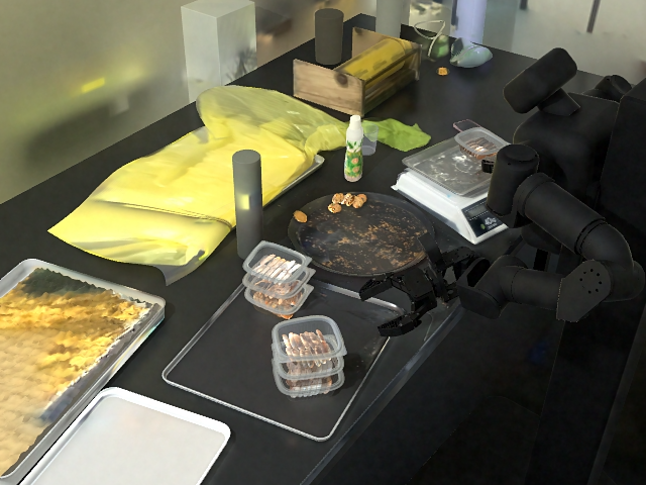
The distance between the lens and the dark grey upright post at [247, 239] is 7.1 ft.
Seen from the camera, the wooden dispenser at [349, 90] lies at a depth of 9.3 ft.
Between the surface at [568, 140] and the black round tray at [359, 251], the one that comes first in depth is the surface at [568, 140].
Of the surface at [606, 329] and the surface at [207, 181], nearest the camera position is the surface at [606, 329].
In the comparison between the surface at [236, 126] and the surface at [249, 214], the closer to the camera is the surface at [249, 214].
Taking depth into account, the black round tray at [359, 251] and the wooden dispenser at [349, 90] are 2.7 ft apart.
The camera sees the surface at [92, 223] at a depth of 7.5 ft.
